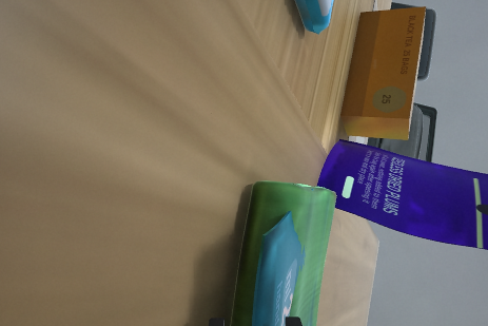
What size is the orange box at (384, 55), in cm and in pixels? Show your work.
Real span ≈ 16.5 cm
Endpoints: (372, 137), (391, 9)
Span in the image = √((391 − 372)² + (137 − 9)²) = 129 px
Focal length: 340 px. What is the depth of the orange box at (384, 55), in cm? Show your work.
Distance = focal length × real span ÷ span in the image = 340 × 16.5 ÷ 129 = 43.5 cm
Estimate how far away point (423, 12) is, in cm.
41.7
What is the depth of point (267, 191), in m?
0.20
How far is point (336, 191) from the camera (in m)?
0.36
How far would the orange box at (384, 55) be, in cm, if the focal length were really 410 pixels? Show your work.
Distance = focal length × real span ÷ span in the image = 410 × 16.5 ÷ 129 = 52.4 cm
